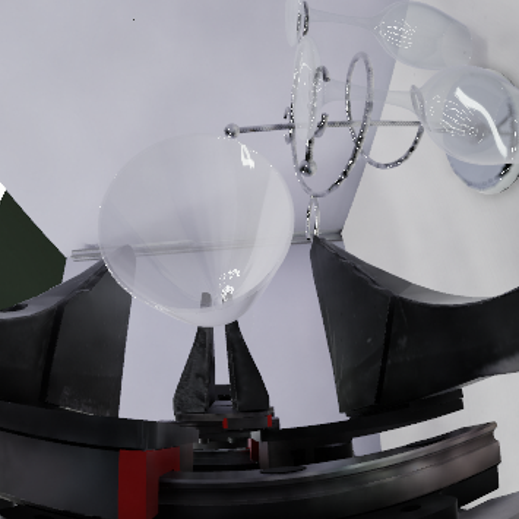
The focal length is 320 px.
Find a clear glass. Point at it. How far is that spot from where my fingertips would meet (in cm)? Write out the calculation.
Where the fingertips would meet: at (222, 239), depth ≈ 14.1 cm
Clear glass: at (167, 203), depth ≈ 12.3 cm
Forward = object depth - fingertip depth = 12.3 - 14.1 = -1.8 cm
Right of the fingertips ≈ -2.1 cm
Down from the fingertips ≈ -1.3 cm
Straight-line distance = √(forward² + right² + down²) = √((-1.8)² + (-2.1)² + (-1.3)²) = 3.1 cm
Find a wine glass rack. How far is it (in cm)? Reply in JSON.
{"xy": [306, 168], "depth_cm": 22.4}
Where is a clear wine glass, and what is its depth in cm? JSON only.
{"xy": [442, 48], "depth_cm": 22.0}
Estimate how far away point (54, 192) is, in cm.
76.1
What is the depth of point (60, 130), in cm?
59.6
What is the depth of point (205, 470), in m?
0.09
